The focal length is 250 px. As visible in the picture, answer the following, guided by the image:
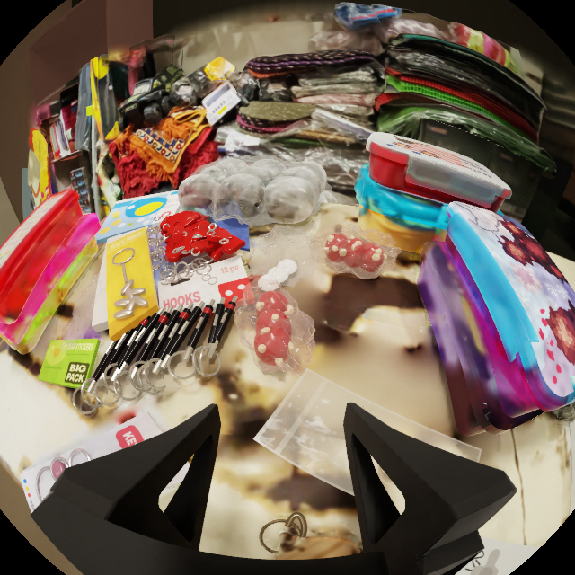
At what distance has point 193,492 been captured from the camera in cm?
6.8

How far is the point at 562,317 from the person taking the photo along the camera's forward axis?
0.317 ft

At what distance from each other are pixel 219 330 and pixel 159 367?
0.058 meters

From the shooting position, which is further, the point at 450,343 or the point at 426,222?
the point at 426,222

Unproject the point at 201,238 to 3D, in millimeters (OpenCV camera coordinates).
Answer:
(-97, -55, 267)

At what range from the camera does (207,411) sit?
0.090m

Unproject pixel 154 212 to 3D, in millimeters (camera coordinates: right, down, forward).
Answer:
(-211, -119, 348)

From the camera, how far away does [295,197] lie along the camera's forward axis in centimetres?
28.1

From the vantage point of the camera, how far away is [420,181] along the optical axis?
21.1 cm

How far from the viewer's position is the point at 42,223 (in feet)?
0.570

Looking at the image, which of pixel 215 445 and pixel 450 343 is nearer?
pixel 215 445

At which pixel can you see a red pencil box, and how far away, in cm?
[48, 225], 18.3 cm

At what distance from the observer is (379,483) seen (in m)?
0.070

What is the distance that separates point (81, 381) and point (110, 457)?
178 millimetres

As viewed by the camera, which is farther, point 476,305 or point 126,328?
point 126,328

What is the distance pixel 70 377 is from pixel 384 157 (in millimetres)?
367

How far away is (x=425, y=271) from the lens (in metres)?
0.226

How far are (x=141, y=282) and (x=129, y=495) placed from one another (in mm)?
224
